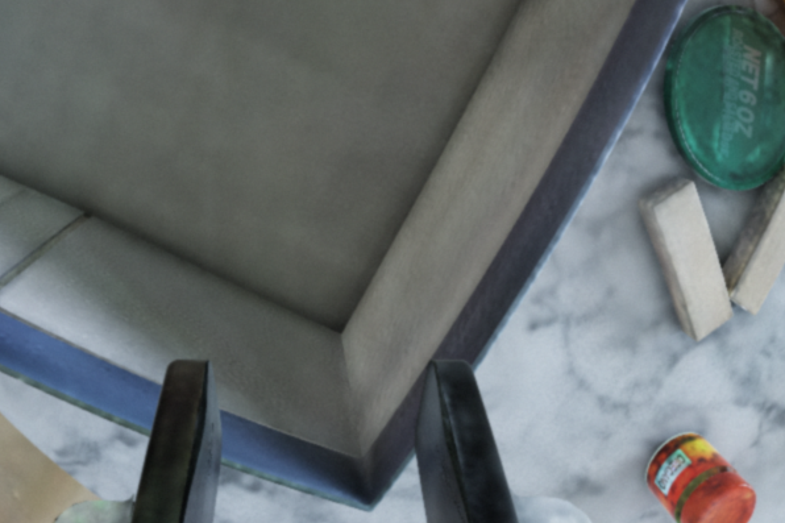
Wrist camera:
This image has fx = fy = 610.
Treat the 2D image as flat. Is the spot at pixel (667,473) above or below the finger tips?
below

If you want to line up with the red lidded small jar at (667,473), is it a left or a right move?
right

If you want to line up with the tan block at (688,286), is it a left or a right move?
right

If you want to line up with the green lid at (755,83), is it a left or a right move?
right

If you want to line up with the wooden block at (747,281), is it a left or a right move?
right

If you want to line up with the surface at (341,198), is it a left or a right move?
right

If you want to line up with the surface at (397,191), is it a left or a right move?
right

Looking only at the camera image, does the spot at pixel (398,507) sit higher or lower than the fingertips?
lower

